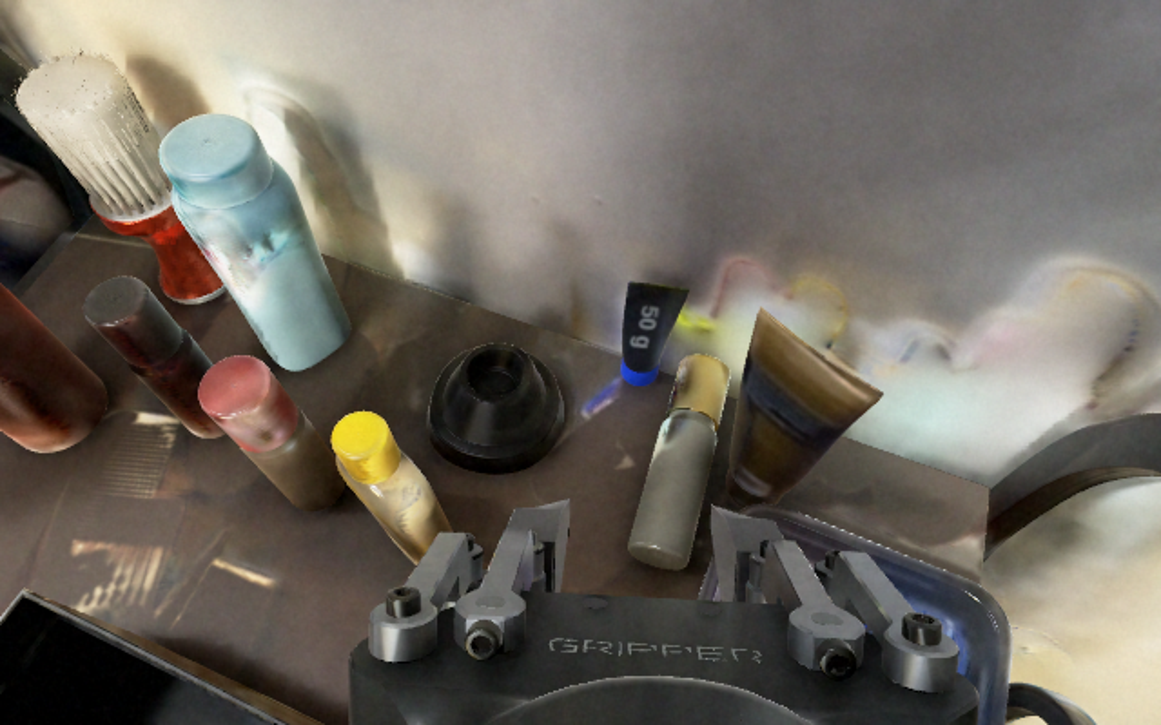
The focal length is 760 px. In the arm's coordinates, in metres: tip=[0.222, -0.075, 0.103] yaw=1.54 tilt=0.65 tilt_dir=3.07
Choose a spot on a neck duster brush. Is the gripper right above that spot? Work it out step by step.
Neck duster brush: at (69, 120)
Spot straight below the gripper: (614, 632)
Error right in the picture ≈ -0.272 m
Error up in the picture ≈ 0.188 m
Picture right, in the arm's axes = (cos(yaw), sin(yaw)) = (cos(1.54), sin(1.54)) = (0.031, 1.000)
Picture up, in the arm's axes = (-sin(yaw), cos(yaw)) = (-1.000, 0.031)
Move = error right * picture right + error up * picture up = -0.272 * (0.031, 1.000) + 0.188 * (-1.000, 0.031) = (-0.196, -0.266) m
Target = tip + move = (0.222, -0.075) + (-0.196, -0.266) = (0.026, -0.341) m
Length of the move = sqrt((-0.196)^2 + (-0.266)^2) = 0.330 m
Lined up (within 0.02 m)? 0.330 >= 0.02, so no
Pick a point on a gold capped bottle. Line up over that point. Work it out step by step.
Gold capped bottle: at (681, 468)
Spot straight below the gripper: (614, 632)
Error right in the picture ≈ 0.031 m
Error up in the picture ≈ 0.078 m
Picture right, in the arm's axes = (cos(yaw), sin(yaw)) = (cos(1.54), sin(1.54)) = (0.031, 1.000)
Picture up, in the arm's axes = (-sin(yaw), cos(yaw)) = (-1.000, 0.031)
Move = error right * picture right + error up * picture up = 0.031 * (0.031, 1.000) + 0.078 * (-1.000, 0.031) = (-0.077, 0.033) m
Target = tip + move = (0.222, -0.075) + (-0.077, 0.033) = (0.145, -0.042) m
Length of the move = sqrt((-0.077)^2 + 0.033^2) = 0.084 m
Lined up already (within 0.02 m)? 0.084 >= 0.02, so no
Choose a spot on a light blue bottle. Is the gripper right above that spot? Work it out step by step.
Light blue bottle: at (253, 260)
Spot straight below the gripper: (614, 632)
Error right in the picture ≈ -0.190 m
Error up in the picture ≈ 0.146 m
Picture right, in the arm's axes = (cos(yaw), sin(yaw)) = (cos(1.54), sin(1.54)) = (0.031, 1.000)
Picture up, in the arm's axes = (-sin(yaw), cos(yaw)) = (-1.000, 0.031)
Move = error right * picture right + error up * picture up = -0.190 * (0.031, 1.000) + 0.146 * (-1.000, 0.031) = (-0.152, -0.185) m
Target = tip + move = (0.222, -0.075) + (-0.152, -0.185) = (0.070, -0.260) m
Length of the move = sqrt((-0.152)^2 + (-0.185)^2) = 0.239 m
Lined up (within 0.02 m)? 0.239 >= 0.02, so no
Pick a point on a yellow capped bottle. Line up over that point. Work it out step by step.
Yellow capped bottle: at (414, 497)
Spot straight below the gripper: (614, 632)
Error right in the picture ≈ -0.091 m
Error up in the picture ≈ 0.032 m
Picture right, in the arm's axes = (cos(yaw), sin(yaw)) = (cos(1.54), sin(1.54)) = (0.031, 1.000)
Picture up, in the arm's axes = (-sin(yaw), cos(yaw)) = (-1.000, 0.031)
Move = error right * picture right + error up * picture up = -0.091 * (0.031, 1.000) + 0.032 * (-1.000, 0.031) = (-0.035, -0.090) m
Target = tip + move = (0.222, -0.075) + (-0.035, -0.090) = (0.187, -0.165) m
Length of the move = sqrt((-0.035)^2 + (-0.090)^2) = 0.097 m
Lined up already (within 0.02 m)? 0.097 >= 0.02, so no
